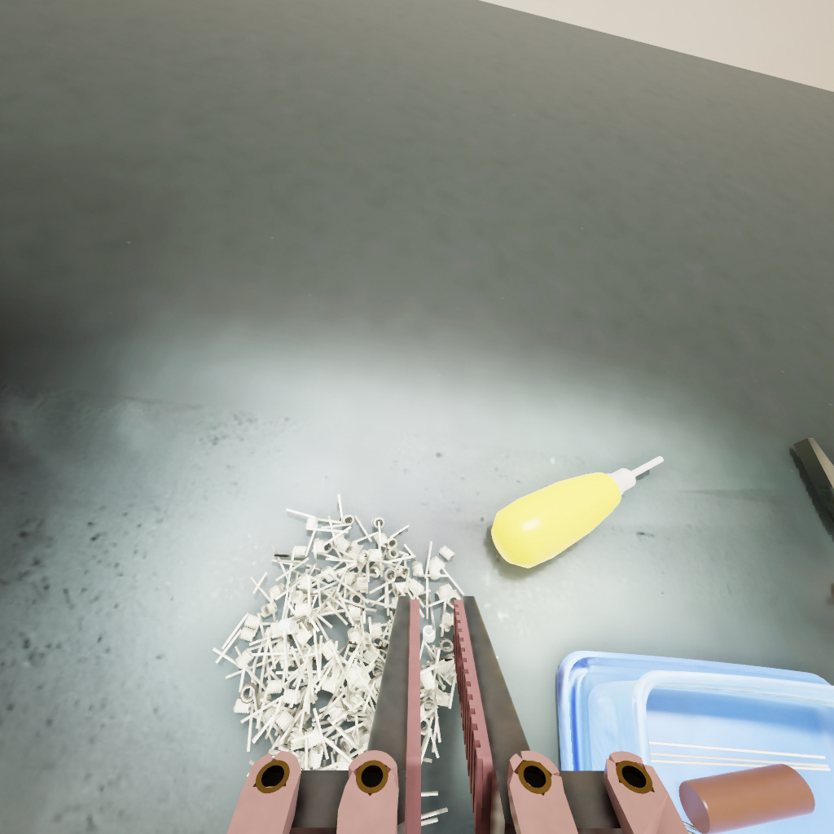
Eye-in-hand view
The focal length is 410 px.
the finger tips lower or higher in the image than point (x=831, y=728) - higher
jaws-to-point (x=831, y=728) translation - 150 millimeters to the right, 47 millimeters down, 7 millimeters forward
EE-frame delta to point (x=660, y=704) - 83 millimeters to the right, 35 millimeters down, 6 millimeters forward
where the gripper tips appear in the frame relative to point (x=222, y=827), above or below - above
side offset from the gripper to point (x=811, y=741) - 141 millimeters to the right
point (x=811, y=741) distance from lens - 153 millimeters
